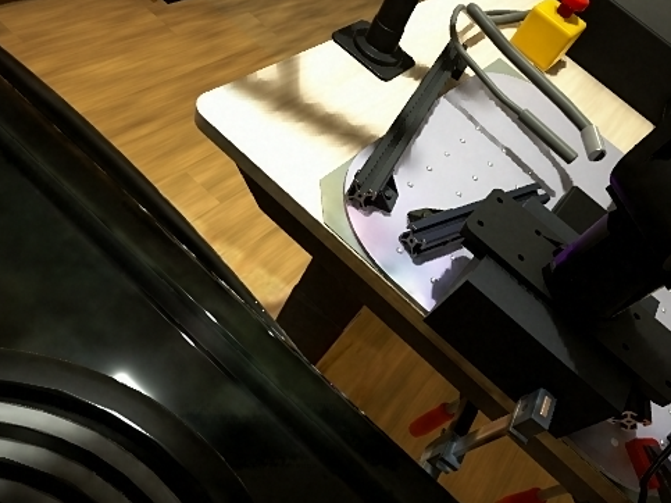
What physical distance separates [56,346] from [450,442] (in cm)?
36.1

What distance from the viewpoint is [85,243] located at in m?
0.21

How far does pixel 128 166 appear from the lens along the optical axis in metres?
0.33

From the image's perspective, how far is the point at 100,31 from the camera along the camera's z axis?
1.68m

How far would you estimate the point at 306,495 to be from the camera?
0.615ft

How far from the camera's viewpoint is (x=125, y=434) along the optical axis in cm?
17.6

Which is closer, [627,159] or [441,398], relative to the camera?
[627,159]

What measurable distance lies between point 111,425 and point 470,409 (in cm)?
38.1

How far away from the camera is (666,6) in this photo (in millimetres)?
872

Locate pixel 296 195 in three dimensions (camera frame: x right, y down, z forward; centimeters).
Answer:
(-3.6, -4.8, 45.9)

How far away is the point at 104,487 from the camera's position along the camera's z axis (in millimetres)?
153

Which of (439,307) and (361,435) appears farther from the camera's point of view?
(439,307)

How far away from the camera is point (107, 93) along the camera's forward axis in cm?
153.7

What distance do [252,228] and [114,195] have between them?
4.037ft

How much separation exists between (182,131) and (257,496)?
1.52m

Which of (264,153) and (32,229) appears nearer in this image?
(32,229)

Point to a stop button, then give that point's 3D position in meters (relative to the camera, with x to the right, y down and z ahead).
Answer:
(538,46), at (0.285, -0.286, 0.778)

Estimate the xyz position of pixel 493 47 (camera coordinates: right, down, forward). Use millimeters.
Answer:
(224, -286, 778)
